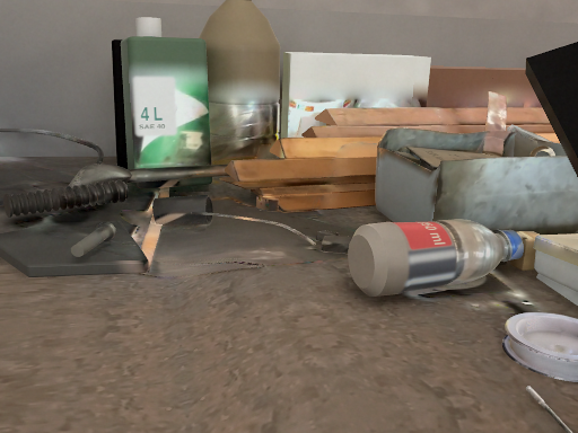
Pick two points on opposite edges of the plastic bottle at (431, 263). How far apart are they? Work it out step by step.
Real size: about 5.8 cm
Opposite edges: (426, 222), (434, 287)
Apparent size = sqrt((434 - 426)^2 + (287 - 222)^2) = 65 px
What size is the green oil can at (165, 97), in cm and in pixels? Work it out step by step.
Real size: about 17.3 cm
Opposite edges: (163, 37), (169, 166)
Apparent size = sqrt((169 - 163)^2 + (166 - 37)^2) = 129 px
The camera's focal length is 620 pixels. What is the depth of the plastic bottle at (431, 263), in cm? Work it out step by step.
Depth = focal length * real size / apparent size = 620 * 5.8 / 65 = 55.3 cm
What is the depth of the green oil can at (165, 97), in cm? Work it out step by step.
Depth = focal length * real size / apparent size = 620 * 17.3 / 129 = 83.1 cm
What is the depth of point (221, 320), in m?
0.53
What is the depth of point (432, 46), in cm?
116.1
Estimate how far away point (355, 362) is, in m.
0.44
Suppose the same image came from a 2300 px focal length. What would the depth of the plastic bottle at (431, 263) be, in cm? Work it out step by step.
Depth = focal length * real size / apparent size = 2300 * 5.8 / 65 = 205.2 cm
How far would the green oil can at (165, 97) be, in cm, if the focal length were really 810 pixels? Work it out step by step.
Depth = focal length * real size / apparent size = 810 * 17.3 / 129 = 108.6 cm
